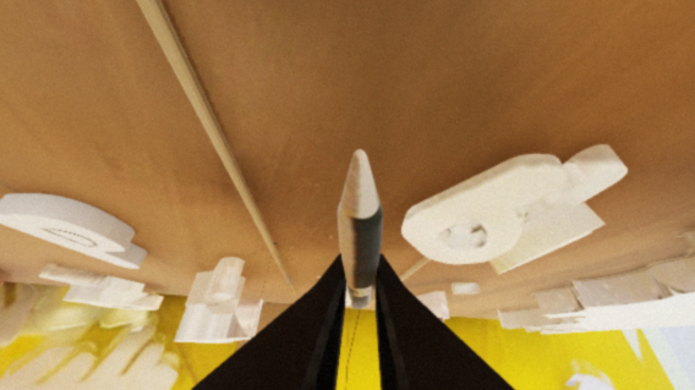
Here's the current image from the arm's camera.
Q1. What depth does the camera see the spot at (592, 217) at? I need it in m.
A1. 0.073

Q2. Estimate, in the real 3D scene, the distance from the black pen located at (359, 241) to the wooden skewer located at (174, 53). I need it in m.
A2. 0.057

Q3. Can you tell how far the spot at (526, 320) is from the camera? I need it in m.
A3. 0.287

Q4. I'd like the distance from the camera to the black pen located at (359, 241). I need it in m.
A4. 0.066

